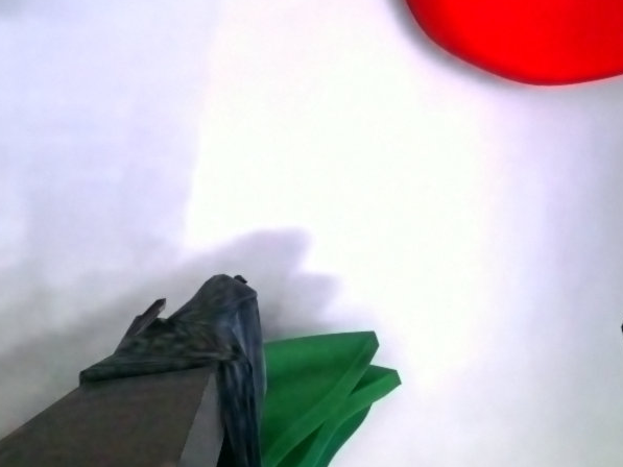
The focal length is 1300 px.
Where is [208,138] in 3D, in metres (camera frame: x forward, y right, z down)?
(0.197, -0.016, -0.014)

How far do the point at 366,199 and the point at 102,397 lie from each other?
0.110 m

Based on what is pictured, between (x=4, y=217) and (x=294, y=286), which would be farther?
(x=294, y=286)

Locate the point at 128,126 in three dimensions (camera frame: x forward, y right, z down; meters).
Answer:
(0.191, -0.027, -0.016)

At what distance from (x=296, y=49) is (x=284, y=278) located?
0.133ft

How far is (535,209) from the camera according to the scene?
0.761 feet

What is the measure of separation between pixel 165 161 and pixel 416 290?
5.7cm

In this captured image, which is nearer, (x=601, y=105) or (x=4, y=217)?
(x=4, y=217)

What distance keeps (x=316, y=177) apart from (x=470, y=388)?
62mm

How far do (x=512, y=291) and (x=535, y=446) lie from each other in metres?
0.042

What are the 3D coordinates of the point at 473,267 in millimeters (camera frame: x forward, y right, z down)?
(232, 29, 6)

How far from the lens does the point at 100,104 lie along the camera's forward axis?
0.187 m

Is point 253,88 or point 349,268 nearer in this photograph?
point 253,88

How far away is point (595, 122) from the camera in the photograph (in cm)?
22.8

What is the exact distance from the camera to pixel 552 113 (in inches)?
8.77

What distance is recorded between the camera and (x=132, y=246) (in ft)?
0.659

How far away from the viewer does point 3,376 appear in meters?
0.202

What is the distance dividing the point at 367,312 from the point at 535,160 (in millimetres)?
40

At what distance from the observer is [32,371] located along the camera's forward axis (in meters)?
0.204

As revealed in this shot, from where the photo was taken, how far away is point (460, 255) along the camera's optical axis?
230 mm

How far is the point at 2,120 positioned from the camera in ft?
0.598
